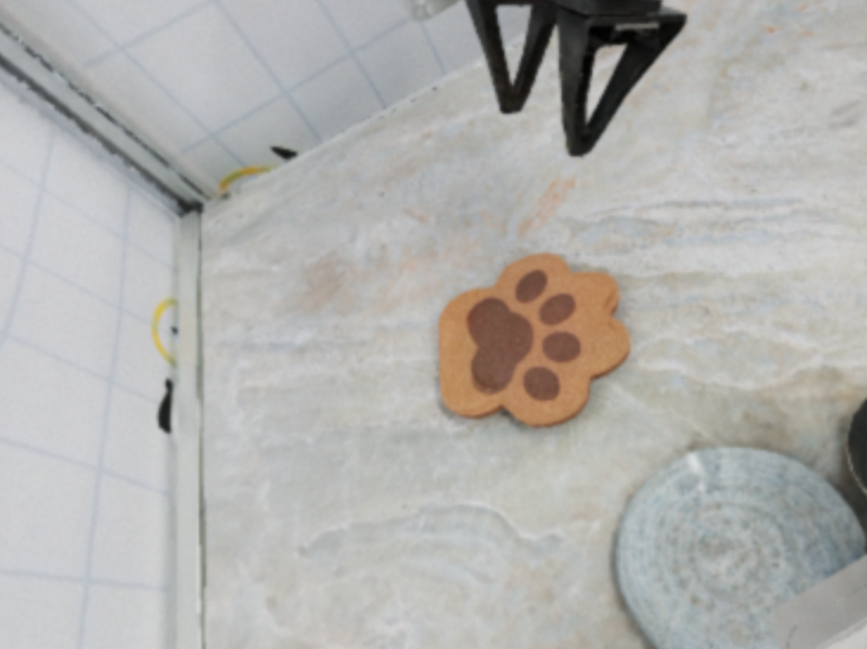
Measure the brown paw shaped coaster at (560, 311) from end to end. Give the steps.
Real size ≈ 12.4 cm
Opposite edges: (438, 341), (630, 341)
Size in pixels = 630 - 438 = 192 px
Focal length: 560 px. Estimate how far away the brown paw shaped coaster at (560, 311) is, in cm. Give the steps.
Distance from the camera = focal length * real size / size in pixels = 560 * 12.4 / 192 = 36.2 cm
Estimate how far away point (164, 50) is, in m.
0.49
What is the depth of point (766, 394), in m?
0.29
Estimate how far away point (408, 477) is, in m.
0.34
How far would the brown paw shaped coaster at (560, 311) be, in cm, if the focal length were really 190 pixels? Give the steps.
Distance from the camera = focal length * real size / size in pixels = 190 * 12.4 / 192 = 12.3 cm
